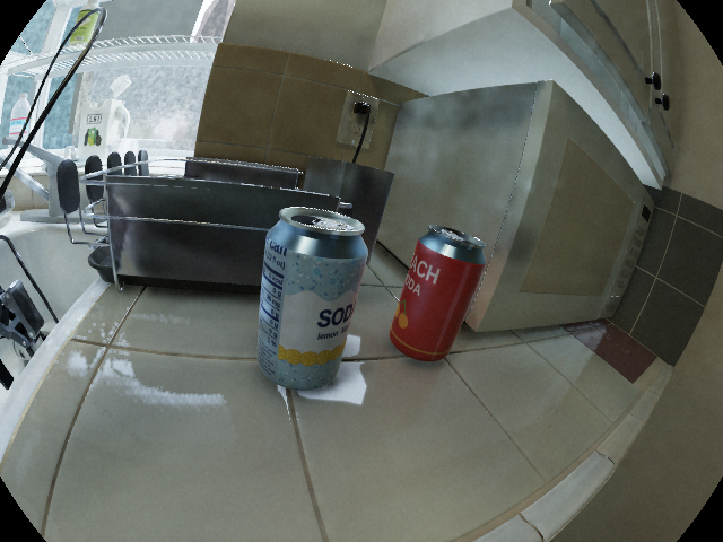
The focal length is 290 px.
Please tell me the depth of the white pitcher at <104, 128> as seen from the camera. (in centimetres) About 50.2 cm.
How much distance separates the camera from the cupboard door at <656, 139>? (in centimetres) About 26.2 cm.
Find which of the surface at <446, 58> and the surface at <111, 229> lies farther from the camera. The surface at <446, 58>.
